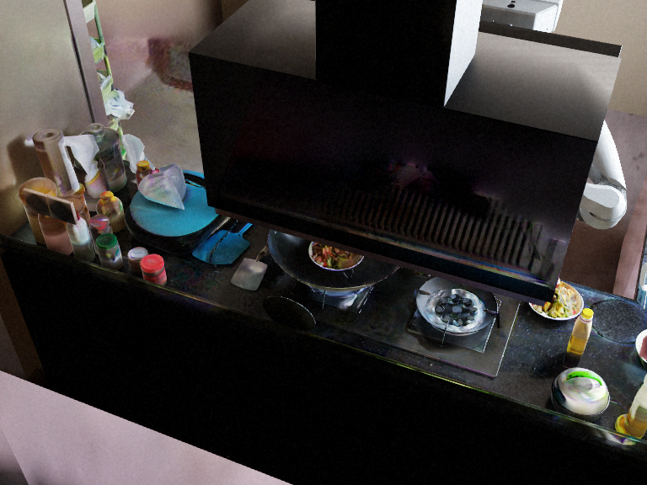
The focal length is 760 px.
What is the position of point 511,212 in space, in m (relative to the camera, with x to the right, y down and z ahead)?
(0.466, -0.074, 1.883)

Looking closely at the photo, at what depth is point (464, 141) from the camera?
195.4 cm

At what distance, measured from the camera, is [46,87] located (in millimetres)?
2601

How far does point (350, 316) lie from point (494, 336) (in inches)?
17.21

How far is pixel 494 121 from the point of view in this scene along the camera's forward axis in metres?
1.95

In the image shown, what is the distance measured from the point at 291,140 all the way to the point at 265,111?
4.63 inches

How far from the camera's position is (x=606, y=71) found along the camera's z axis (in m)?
1.68

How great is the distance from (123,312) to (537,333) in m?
1.34

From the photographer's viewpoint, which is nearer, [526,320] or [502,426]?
[502,426]

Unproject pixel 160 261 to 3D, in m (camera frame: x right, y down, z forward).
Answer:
(-0.514, 0.060, 2.400)

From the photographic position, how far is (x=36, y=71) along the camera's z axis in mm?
2536

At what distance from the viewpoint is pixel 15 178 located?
2582 mm

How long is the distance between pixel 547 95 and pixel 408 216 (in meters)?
0.49

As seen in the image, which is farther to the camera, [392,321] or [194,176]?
[194,176]

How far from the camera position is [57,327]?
2780 millimetres

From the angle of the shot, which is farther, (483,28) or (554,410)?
(554,410)

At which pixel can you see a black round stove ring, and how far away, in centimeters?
(492,303), 232.0 centimeters

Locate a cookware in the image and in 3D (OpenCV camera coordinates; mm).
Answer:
(588,387), at (711, 390, 2042)

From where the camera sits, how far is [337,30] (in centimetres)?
155.8
